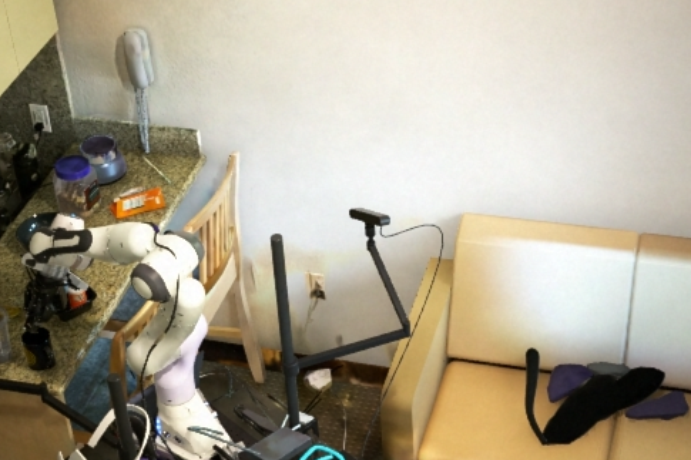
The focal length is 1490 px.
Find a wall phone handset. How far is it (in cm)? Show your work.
Position in the image: (141, 50)
Edges: (132, 28), (143, 89)
Size in pixels = sqrt((143 - 132)^2 + (89 - 28)^2) = 62 px
Physical size: about 21.4 cm
Depth = focal length * physical size / size in pixels = 1490 * 21.4 / 62 = 514.3 cm
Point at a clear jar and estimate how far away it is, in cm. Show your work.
Position in the image: (84, 192)
Edges: (57, 198), (99, 189)
Size in pixels = sqrt((99 - 57)^2 + (198 - 189)^2) = 43 px
Physical size: about 14.0 cm
Depth = focal length * physical size / size in pixels = 1490 * 14.0 / 43 = 485.1 cm
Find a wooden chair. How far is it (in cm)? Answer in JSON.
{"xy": [228, 249], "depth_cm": 509.4}
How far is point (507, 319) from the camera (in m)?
4.88
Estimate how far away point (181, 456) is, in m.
4.21
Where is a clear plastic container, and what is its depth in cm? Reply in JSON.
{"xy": [0, 352], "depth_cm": 429.9}
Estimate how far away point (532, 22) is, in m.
4.46
